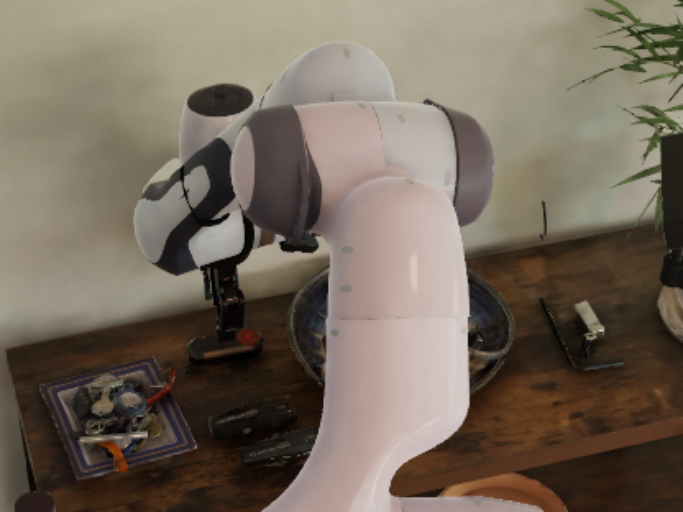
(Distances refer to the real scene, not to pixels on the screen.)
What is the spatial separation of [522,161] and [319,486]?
0.973 m

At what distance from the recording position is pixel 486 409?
1.998m

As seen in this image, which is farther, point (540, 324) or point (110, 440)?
point (540, 324)

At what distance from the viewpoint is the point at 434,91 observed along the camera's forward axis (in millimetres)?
2028

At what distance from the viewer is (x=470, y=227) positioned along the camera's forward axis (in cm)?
218.5

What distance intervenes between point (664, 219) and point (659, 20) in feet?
1.874

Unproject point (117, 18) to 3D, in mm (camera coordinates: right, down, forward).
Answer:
(-248, -263, 1832)

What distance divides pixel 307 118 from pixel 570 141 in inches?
34.80

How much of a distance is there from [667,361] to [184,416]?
0.602 meters

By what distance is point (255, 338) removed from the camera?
80.73 inches

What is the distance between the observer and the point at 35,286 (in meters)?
2.025

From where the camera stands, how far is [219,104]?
1734 millimetres

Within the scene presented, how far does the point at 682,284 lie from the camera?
1.685m

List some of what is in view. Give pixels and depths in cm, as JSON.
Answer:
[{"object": "small rectangular block", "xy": [590, 335], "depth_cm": 208.1}]

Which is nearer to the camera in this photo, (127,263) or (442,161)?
(442,161)

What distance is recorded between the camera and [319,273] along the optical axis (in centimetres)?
211.3

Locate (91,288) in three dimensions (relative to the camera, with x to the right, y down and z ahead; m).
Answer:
(-0.310, 0.040, 2.053)

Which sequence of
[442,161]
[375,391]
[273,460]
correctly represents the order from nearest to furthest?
[375,391]
[442,161]
[273,460]
